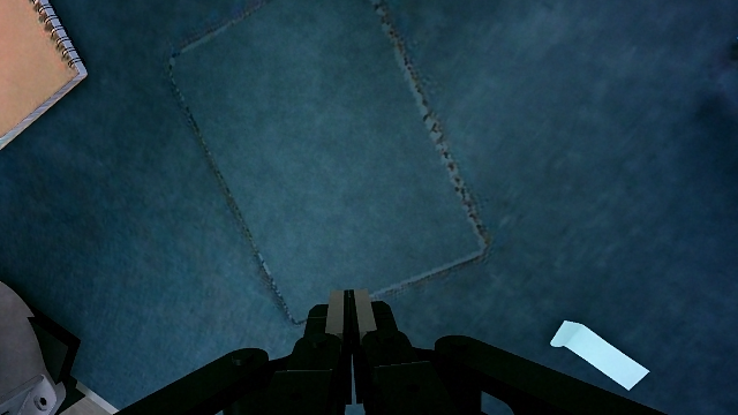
Input: Distance, the surface at column 603, row 402 to the surface at column 57, row 62?
Output: 40.8 centimeters
Input: Depth estimate for the surface at column 345, row 351, please.
Output: 11.8 centimeters
Input: Find the distance between the surface at column 603, row 402 and the camera.
Output: 8.2 centimeters
Input: Tell me how far it is between the surface at column 68, row 355 and the surface at column 193, row 410.
Output: 39.2 centimeters
Input: How far is the surface at column 38, row 389 located from the surface at column 371, row 336?
Output: 43.4 centimeters
Input: I'd like to know how much farther the surface at column 68, row 355 is than the surface at column 371, row 336 from where the camera is.
Output: 27.0 centimeters
